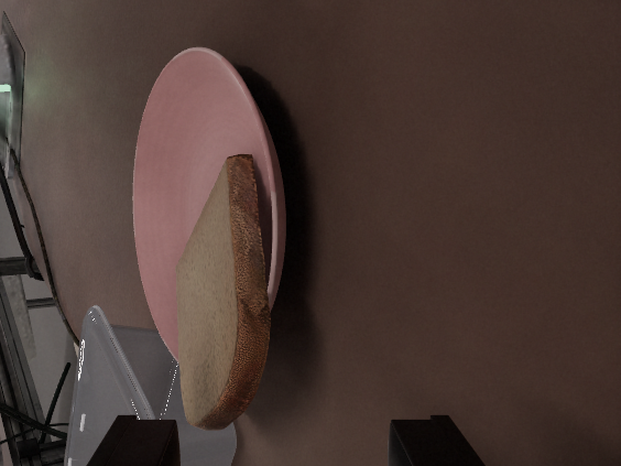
Measured from the fingertips in the gripper frame, point (306,456) lies 0.7 inches to the right, 3.3 inches down and 6.9 inches forward.
To grasp the bread slice at (220,320), the jaws have to slide left.
Along where the gripper points, the separation between its tips and the bread slice at (220,320) is 6.6 inches.
Comparing point (606,114) with point (203,122), the fingertips are nearer to point (606,114).
